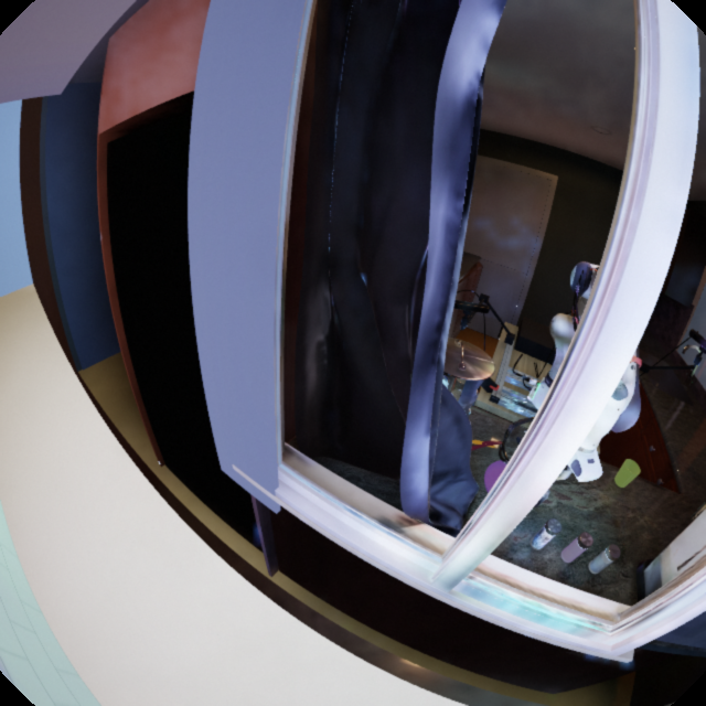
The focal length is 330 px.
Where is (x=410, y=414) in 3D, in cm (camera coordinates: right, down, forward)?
(8.5, 9.0, 46.8)

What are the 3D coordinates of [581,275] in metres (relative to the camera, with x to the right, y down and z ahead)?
(0.623, -0.212, 0.723)

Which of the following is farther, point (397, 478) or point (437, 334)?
point (397, 478)

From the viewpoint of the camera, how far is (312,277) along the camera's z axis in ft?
1.847

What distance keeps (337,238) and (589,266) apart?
2.304 ft

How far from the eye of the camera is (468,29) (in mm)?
214

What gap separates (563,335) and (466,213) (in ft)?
2.999

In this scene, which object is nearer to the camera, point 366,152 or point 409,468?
point 366,152

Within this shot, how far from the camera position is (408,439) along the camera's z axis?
1.615 feet

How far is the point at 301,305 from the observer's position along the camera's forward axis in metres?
0.567

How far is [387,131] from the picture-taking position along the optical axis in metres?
0.383

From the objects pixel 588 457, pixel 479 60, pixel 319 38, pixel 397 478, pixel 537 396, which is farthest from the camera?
pixel 537 396

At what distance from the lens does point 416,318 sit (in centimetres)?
46.4

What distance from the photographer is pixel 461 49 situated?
0.231m

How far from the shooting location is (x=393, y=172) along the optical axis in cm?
40.4

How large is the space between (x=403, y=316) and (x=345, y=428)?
39.2 centimetres

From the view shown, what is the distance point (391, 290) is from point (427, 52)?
1.166ft
